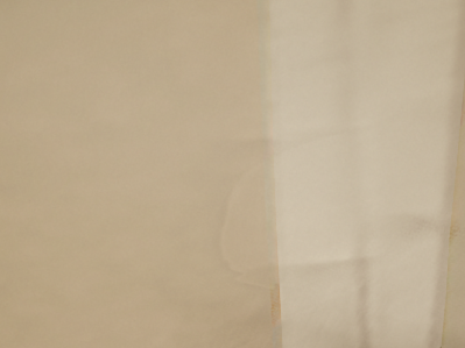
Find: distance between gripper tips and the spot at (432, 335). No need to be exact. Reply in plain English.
The fingertips are 12 in from the spot at (432, 335).

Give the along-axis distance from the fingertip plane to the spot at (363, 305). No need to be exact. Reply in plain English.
It's 7 in.

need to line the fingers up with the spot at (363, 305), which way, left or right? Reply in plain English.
Pretty sure it's right.

